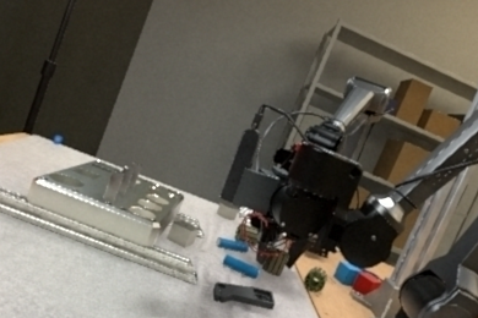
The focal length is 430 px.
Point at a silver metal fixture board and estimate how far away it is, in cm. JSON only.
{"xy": [125, 220], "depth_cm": 61.2}
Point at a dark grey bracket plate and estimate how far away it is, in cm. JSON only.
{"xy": [223, 290], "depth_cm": 61.8}
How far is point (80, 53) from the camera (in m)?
2.179
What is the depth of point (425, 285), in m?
0.521
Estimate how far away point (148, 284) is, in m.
0.574
